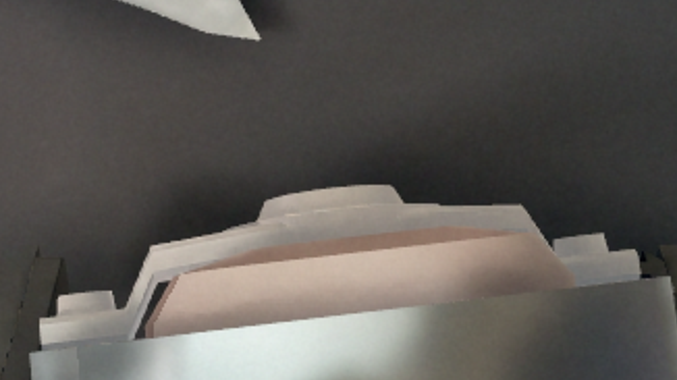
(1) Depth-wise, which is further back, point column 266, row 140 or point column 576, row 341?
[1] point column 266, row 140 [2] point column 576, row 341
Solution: [1]
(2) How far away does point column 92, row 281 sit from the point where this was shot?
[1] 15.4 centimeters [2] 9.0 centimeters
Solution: [1]
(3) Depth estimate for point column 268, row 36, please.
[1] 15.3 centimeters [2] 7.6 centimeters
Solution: [1]
